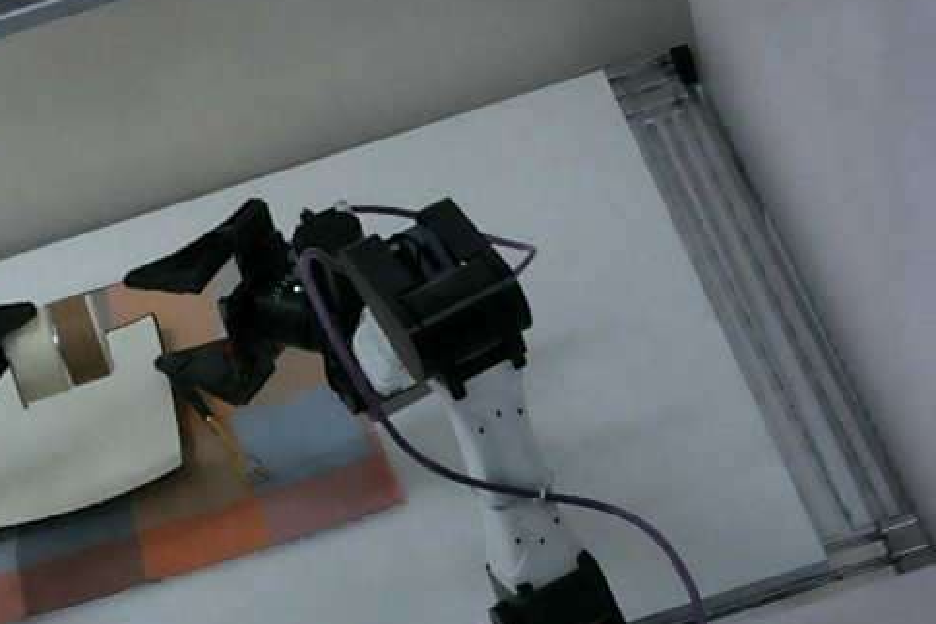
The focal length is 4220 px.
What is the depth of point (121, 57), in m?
3.755
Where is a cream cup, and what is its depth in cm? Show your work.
Pixel: (55, 361)
Edge pixels: (7, 365), (104, 333)
Size in the image = √((104 - 7)² + (365 - 333)²) = 102 px
True size ≈ 8.2 cm
Distance = focal length × true size / size in the image = 4220 × 8.2 / 102 = 339.3 cm
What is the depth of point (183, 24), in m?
3.745
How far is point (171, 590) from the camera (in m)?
3.478
